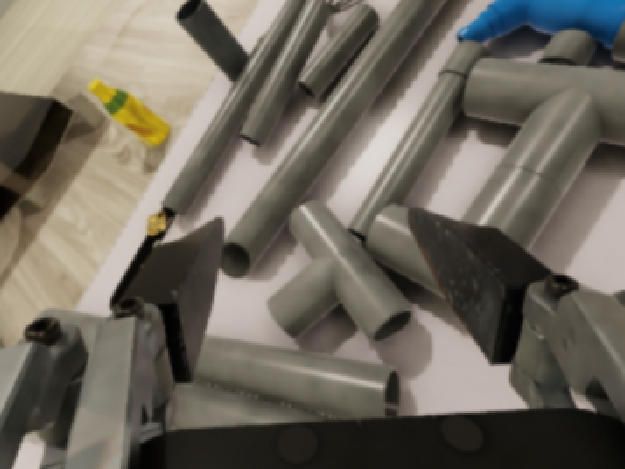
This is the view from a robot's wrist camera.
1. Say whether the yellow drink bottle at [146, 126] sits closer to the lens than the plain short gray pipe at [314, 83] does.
No.
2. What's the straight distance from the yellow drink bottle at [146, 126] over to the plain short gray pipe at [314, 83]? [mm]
588 mm.
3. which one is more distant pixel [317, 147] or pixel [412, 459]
Pixel [317, 147].
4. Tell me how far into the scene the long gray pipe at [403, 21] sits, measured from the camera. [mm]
249 mm.
